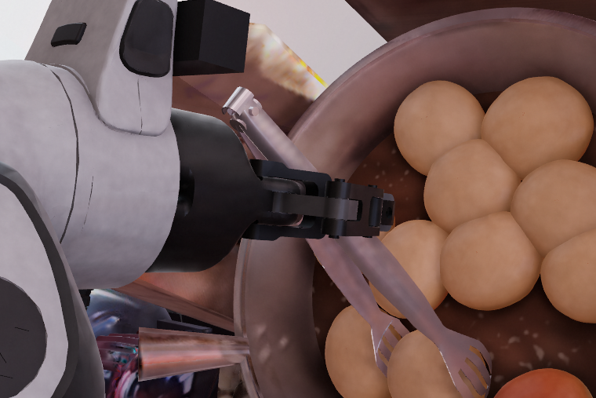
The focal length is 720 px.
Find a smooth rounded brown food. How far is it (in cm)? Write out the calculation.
Location: (477, 176)
Edges: (424, 199), (510, 168)
Apparent size = √((510 - 424)² + (199 - 168)²) = 91 px
True size ≈ 7.0 cm
Depth = focal length · true size / apparent size = 720 · 7.0 / 91 = 55.4 cm
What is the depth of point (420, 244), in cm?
54.7
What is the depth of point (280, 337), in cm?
60.5
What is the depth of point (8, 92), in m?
0.242
